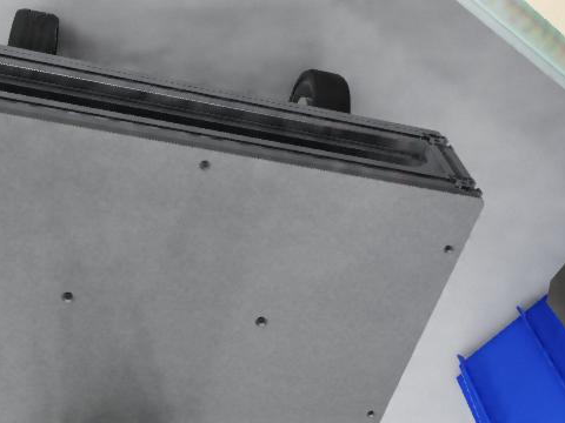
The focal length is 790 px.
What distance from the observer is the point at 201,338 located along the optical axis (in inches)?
30.69

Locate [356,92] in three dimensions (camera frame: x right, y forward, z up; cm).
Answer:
(10.0, 107.0, 16.2)

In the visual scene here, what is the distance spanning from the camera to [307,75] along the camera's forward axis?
3.179ft

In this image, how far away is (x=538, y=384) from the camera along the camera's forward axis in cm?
122.7

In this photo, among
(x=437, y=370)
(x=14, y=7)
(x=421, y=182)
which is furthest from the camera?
(x=437, y=370)

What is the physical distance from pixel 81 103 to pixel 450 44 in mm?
534

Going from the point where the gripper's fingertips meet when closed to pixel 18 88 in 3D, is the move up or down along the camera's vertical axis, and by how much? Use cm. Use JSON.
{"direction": "up", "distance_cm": 10.7}

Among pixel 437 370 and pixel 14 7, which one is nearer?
pixel 14 7

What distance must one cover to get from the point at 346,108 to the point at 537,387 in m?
0.589

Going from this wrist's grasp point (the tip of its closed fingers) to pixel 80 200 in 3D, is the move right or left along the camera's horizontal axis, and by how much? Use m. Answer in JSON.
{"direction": "left", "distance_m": 0.167}

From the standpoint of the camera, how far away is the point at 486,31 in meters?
1.047

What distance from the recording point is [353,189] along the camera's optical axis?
2.320ft

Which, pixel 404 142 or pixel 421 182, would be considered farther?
pixel 404 142

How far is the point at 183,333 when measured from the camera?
30.40 inches

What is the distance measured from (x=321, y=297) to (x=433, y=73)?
17.20 inches

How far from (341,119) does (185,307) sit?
0.246m

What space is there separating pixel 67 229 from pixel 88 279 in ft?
0.188

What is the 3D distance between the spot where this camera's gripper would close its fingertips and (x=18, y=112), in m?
0.571

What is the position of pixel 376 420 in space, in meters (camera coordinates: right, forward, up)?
(0.104, 0.880, -0.233)

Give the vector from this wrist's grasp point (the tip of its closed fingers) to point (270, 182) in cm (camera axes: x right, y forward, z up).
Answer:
(-0.5, 58.8, 2.1)

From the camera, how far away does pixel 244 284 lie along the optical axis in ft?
2.459

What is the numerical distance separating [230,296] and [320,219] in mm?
119

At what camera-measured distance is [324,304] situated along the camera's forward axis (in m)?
0.777

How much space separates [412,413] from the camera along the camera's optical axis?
1.441m

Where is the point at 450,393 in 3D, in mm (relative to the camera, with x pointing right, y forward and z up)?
(302, 1425, -328)

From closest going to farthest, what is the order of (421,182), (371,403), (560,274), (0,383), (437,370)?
(560,274), (421,182), (0,383), (371,403), (437,370)

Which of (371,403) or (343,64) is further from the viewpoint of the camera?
(343,64)
